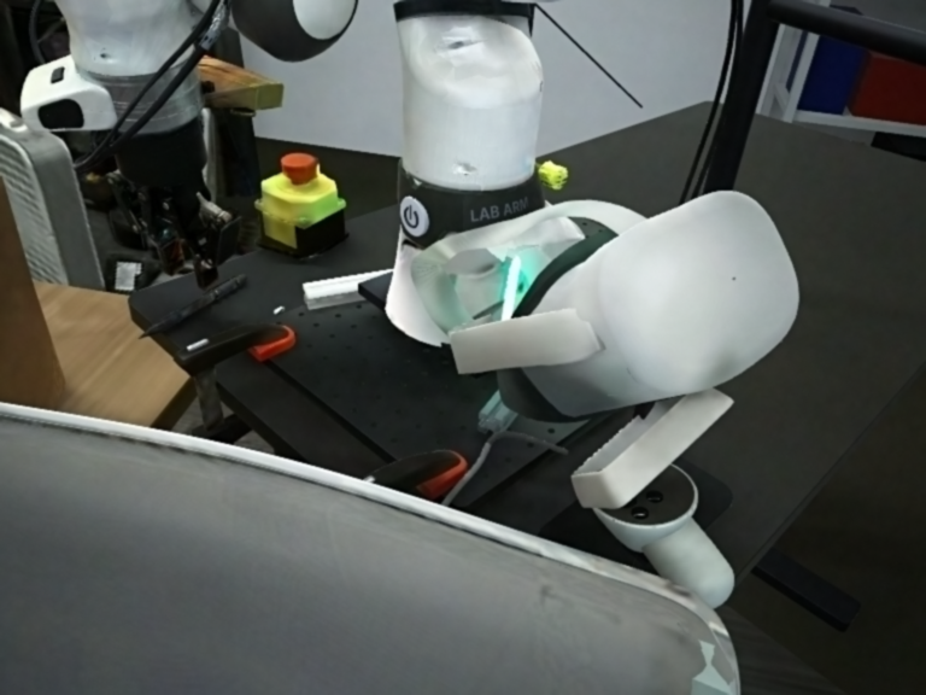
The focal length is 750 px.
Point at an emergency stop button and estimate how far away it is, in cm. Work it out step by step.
Pixel: (293, 200)
Edges: (302, 153), (302, 260)
Apparent span = 260 - 153 = 107 px
Actual span ≈ 12.0 cm
Depth = focal length × actual span / apparent span = 750 × 12.0 / 107 = 84.1 cm
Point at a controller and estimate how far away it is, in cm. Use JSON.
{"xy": [664, 526], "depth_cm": 44.6}
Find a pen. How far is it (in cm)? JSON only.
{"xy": [205, 299], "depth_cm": 75.5}
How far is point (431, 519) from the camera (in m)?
0.308
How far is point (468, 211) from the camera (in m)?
0.591
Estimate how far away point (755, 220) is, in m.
0.461
